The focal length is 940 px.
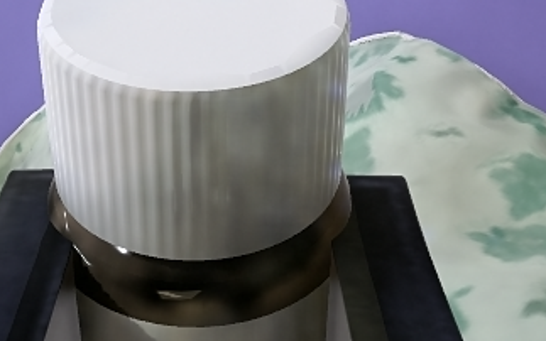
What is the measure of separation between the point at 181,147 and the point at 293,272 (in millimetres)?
14

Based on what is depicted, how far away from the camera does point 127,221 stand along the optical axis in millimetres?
61

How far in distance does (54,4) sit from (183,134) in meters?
0.014

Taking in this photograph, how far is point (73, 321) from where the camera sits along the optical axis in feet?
0.221

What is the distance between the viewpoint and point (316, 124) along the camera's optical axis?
6.1 cm

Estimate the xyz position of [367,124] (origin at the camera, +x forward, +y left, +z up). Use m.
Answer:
(0.191, -0.019, 0.009)

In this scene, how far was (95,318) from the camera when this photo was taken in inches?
2.66

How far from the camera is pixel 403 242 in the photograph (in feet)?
0.225

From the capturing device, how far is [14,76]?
303 mm

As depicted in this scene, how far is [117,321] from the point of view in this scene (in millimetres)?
66

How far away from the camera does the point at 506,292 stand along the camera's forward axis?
0.513ft

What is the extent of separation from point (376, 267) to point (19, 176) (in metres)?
0.030

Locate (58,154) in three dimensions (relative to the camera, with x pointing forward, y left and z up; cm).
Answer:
(6.3, 1.5, 0.1)

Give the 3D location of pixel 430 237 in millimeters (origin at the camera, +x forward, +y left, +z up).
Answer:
(171, -28, -12)

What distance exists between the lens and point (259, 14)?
61mm

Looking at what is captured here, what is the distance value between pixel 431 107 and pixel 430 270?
4.94 inches

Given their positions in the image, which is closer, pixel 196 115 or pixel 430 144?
pixel 196 115
